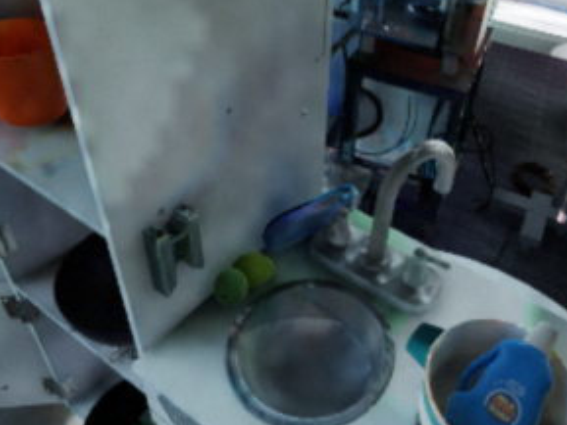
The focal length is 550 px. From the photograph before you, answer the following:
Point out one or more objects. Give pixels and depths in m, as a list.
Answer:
- sink basin (336, 353): 0.624 m
- blue sponge (312, 216): 0.616 m
- trolley (434, 79): 1.785 m

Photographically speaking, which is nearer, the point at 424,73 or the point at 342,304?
the point at 342,304

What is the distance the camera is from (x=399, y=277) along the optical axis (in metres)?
0.605

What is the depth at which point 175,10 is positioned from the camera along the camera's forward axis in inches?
15.48

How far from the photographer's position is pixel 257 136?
0.546 meters

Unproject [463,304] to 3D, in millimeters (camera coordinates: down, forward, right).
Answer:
(101, 596, 199)

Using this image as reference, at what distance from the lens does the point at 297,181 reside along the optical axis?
65.2 cm

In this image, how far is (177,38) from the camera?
16.03 inches

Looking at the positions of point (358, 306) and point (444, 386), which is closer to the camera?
point (444, 386)

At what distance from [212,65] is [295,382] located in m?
0.345

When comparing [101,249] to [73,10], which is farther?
[101,249]

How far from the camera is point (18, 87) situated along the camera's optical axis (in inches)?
20.54

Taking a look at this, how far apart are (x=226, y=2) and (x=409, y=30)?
1354mm

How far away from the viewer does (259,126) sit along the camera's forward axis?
0.540m

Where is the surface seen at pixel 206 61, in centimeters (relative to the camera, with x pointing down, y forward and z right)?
(-12.1, 44.2, -5.9)

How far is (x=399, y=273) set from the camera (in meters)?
0.609

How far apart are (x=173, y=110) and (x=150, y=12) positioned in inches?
3.30

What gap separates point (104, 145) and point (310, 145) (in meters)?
0.279
